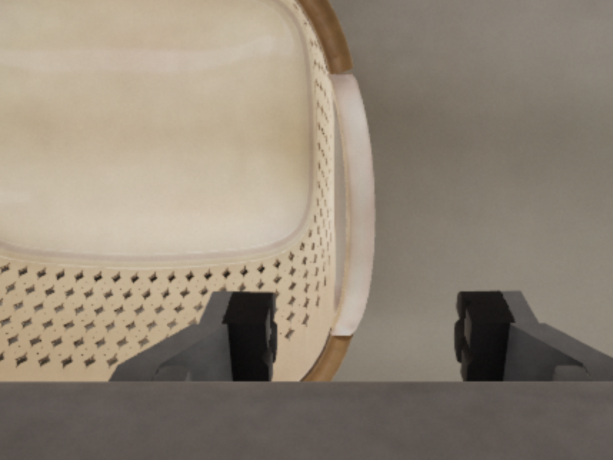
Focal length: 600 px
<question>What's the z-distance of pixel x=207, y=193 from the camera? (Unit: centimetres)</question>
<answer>The depth is 39.6 centimetres.</answer>
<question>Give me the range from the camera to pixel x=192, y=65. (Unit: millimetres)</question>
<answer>It's about 365 millimetres away.</answer>
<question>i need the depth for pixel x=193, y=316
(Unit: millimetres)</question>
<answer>Its depth is about 371 millimetres.</answer>
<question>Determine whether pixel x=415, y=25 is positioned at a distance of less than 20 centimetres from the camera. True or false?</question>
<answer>False.</answer>
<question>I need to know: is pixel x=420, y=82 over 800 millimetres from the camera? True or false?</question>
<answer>False.</answer>
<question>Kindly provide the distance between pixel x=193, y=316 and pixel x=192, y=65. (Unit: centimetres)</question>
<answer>I'd say 15.2 centimetres.</answer>
